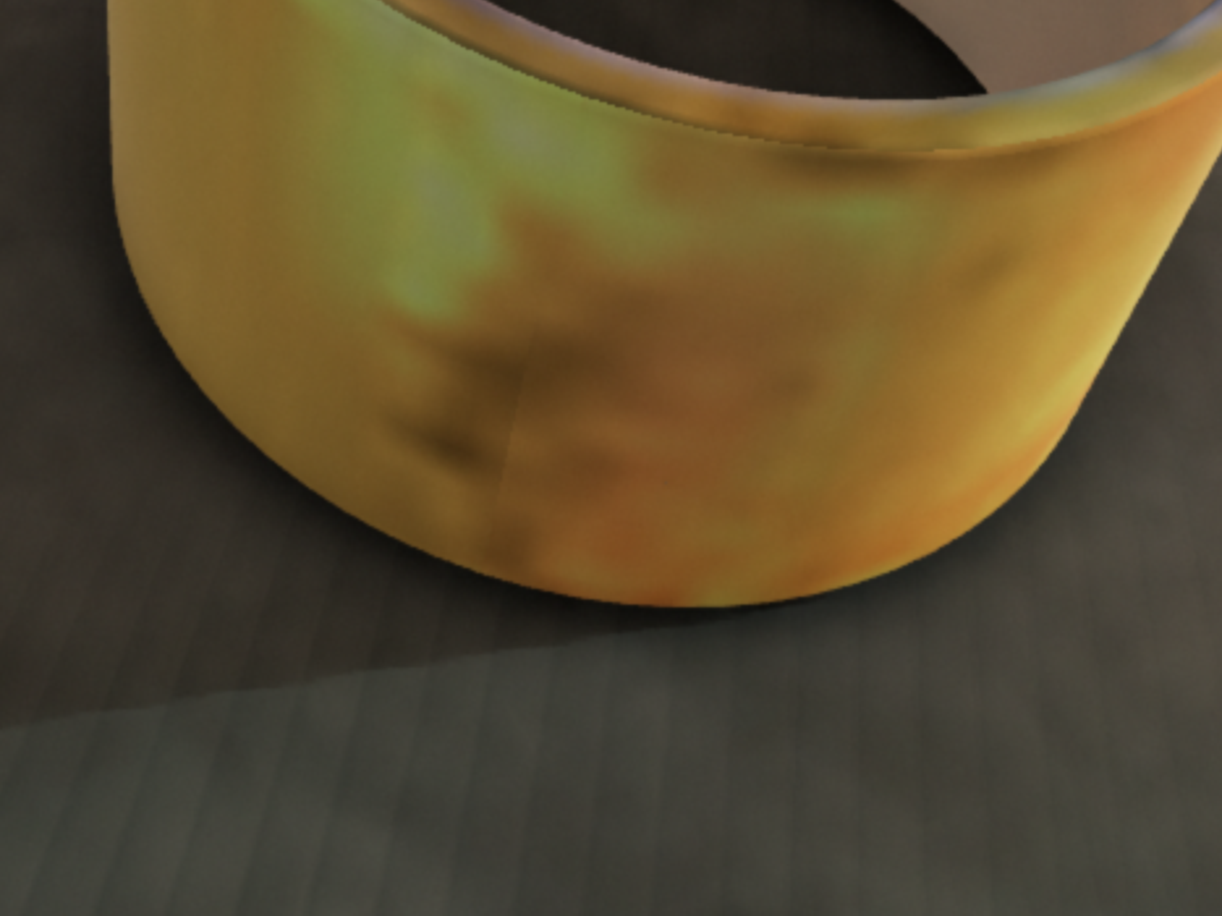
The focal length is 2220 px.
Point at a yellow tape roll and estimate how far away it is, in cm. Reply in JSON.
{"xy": [393, 263], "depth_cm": 14.3}
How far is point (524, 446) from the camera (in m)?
0.15
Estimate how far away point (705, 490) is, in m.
0.16
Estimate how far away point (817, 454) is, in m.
0.15
